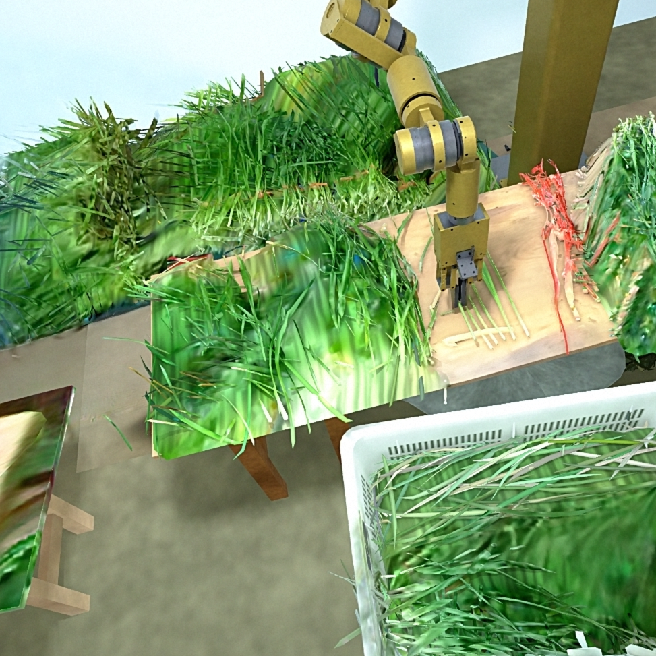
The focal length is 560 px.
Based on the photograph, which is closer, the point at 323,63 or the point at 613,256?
the point at 613,256

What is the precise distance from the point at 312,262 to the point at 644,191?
26.93 inches

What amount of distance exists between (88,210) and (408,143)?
132.3cm

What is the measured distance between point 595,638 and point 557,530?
0.188m

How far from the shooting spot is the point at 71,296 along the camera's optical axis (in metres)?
1.868

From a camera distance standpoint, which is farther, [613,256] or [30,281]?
[30,281]

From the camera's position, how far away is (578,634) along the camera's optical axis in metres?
0.882

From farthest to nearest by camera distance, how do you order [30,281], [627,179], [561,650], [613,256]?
1. [30,281]
2. [627,179]
3. [613,256]
4. [561,650]

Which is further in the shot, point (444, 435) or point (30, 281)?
point (30, 281)

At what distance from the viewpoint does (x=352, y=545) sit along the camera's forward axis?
39.67 inches

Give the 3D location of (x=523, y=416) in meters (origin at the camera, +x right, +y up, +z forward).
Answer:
(0.385, -0.175, 1.099)

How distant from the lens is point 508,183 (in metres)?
1.840

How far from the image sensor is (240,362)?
1.084m

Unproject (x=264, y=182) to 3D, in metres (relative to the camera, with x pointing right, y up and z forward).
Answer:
(-0.206, 0.475, 1.821)

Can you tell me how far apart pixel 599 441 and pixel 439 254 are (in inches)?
20.00

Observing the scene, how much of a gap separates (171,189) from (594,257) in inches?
53.11

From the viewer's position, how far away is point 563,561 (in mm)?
1018

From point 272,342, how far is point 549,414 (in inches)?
22.10

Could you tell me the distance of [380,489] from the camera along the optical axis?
1.136 m

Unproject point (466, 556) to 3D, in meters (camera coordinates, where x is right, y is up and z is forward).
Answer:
(0.254, -0.419, 1.032)

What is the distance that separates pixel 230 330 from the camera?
1.158 meters

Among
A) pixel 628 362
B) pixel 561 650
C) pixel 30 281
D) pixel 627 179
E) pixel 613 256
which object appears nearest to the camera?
pixel 561 650

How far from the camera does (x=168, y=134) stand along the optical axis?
6.670 feet
